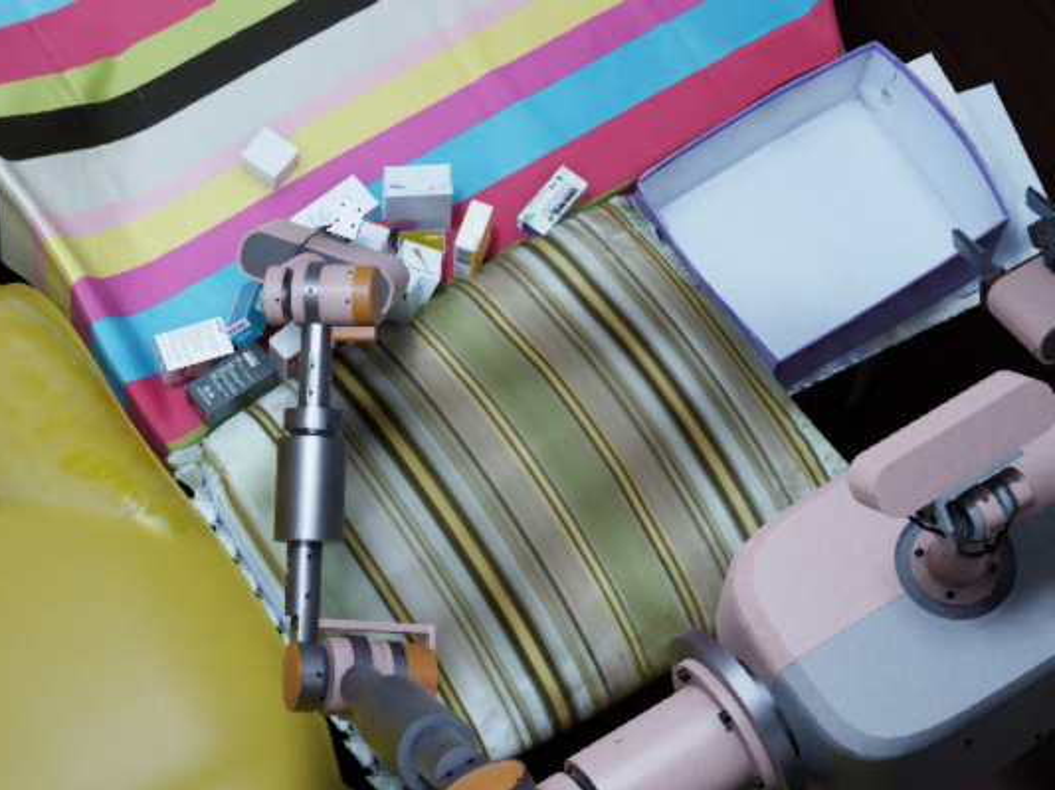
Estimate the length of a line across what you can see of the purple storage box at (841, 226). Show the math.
Real size ≈ 26.5 cm
Endpoints: (762, 97), (900, 322)
Size in the image = √((900 − 762)² + (322 − 97)²) = 264 px
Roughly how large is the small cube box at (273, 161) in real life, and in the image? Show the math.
Real size ≈ 5.1 cm
Endpoints: (249, 144), (291, 174)
Size in the image = √((291 − 249)² + (174 − 144)²) = 52 px
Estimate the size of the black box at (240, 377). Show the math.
Real size ≈ 8.8 cm
Endpoints: (193, 409), (270, 359)
Size in the image = √((270 − 193)² + (409 − 359)²) = 92 px
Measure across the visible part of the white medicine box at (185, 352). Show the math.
Real size ≈ 7.4 cm
Endpoints: (156, 361), (229, 339)
Size in the image = √((229 − 156)² + (361 − 339)²) = 76 px
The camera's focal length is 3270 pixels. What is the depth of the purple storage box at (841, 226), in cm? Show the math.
Depth = focal length × real size / size in the image = 3270 × 26.5 / 264 = 328.2 cm
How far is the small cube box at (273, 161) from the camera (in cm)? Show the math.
Depth = focal length × real size / size in the image = 3270 × 5.1 / 52 = 320.7 cm
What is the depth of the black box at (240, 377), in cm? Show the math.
Depth = focal length × real size / size in the image = 3270 × 8.8 / 92 = 312.8 cm
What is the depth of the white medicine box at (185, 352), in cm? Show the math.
Depth = focal length × real size / size in the image = 3270 × 7.4 / 76 = 318.4 cm
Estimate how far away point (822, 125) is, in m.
3.39
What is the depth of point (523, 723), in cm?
300.8
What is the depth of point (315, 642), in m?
2.77
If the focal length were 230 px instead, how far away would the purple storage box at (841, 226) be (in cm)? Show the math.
Depth = focal length × real size / size in the image = 230 × 26.5 / 264 = 23.1 cm
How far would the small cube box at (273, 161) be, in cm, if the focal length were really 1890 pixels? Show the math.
Depth = focal length × real size / size in the image = 1890 × 5.1 / 52 = 185.4 cm
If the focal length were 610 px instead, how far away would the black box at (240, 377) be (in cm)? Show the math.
Depth = focal length × real size / size in the image = 610 × 8.8 / 92 = 58.3 cm
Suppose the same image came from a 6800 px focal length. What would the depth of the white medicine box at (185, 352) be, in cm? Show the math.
Depth = focal length × real size / size in the image = 6800 × 7.4 / 76 = 662.1 cm
